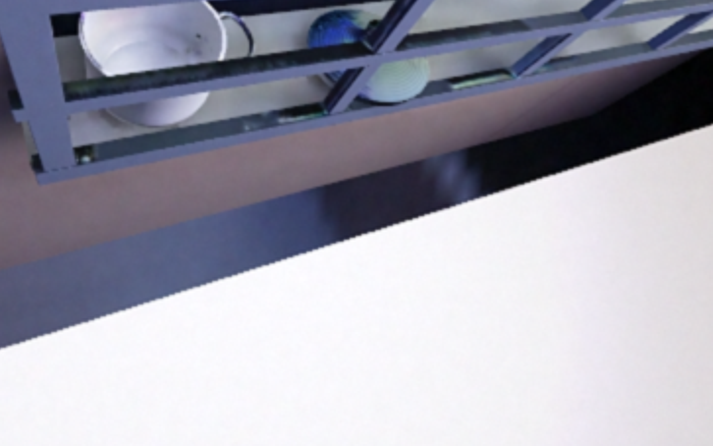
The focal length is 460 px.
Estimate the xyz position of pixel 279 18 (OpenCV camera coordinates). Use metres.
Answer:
(-0.126, -0.321, 0.663)

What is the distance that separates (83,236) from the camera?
4.076 feet

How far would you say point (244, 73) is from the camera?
1.400 ft

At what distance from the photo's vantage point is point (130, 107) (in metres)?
0.453

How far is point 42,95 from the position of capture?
0.309 metres

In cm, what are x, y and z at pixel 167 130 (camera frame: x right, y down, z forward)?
(-23.4, -11.3, 50.5)

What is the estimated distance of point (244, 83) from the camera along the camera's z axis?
0.441 meters

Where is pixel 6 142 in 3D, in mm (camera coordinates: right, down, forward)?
(-610, -136, 647)

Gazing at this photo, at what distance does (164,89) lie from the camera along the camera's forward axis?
0.384 m

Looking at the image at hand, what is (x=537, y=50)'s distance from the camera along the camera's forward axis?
77.9cm

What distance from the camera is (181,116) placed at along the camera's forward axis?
50.6 centimetres

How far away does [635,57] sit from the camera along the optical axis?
100.4 cm
